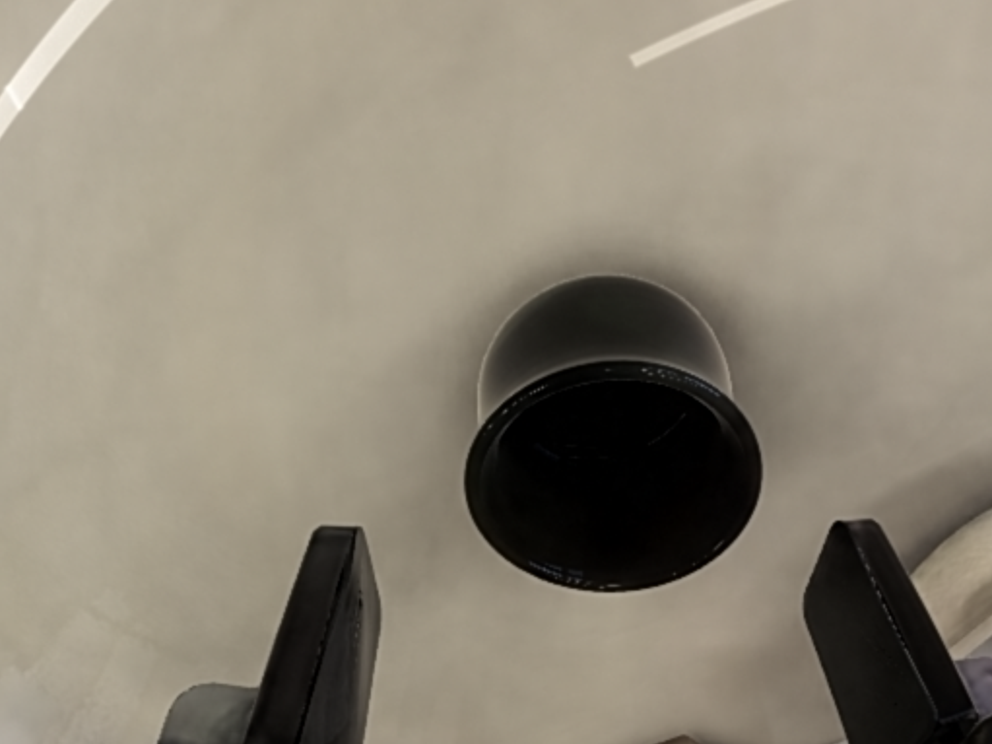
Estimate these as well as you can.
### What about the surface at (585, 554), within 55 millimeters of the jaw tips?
yep

